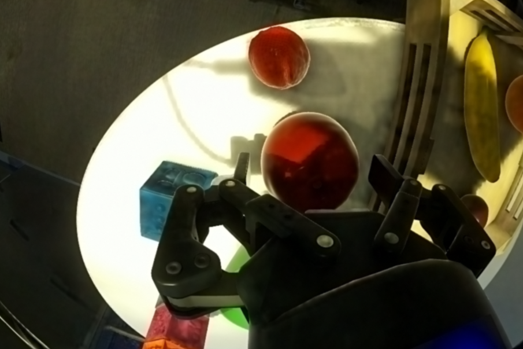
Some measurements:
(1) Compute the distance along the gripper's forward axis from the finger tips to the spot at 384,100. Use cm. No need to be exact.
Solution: ~4 centimeters
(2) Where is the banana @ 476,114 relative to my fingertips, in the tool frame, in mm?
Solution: right by 167 millimeters / up by 43 millimeters / forward by 8 millimeters
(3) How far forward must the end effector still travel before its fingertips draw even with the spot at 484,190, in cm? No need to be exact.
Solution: ~3 centimeters
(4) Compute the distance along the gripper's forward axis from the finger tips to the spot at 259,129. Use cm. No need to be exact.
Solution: ~4 centimeters
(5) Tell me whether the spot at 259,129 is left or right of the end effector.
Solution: left
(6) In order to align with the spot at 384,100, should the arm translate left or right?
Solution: right
